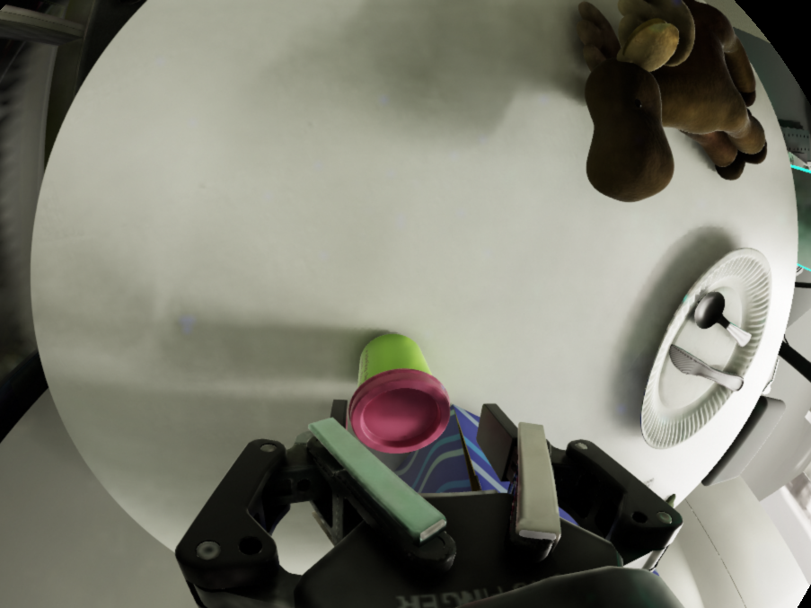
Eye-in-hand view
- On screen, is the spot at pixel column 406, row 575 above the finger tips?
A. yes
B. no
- B
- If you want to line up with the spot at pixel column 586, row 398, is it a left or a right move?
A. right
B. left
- A
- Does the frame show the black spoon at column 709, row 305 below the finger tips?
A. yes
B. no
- B
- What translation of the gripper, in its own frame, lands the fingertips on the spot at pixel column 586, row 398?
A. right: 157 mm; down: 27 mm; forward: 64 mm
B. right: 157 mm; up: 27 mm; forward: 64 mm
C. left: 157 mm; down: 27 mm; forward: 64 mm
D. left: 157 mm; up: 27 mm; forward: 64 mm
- A
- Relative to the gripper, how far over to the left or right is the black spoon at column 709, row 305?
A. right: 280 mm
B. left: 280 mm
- A
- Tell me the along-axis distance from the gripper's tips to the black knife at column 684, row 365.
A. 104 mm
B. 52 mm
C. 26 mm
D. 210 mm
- B
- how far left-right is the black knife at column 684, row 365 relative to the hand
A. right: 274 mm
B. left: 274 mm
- A
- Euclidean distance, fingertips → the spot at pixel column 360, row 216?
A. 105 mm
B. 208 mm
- A
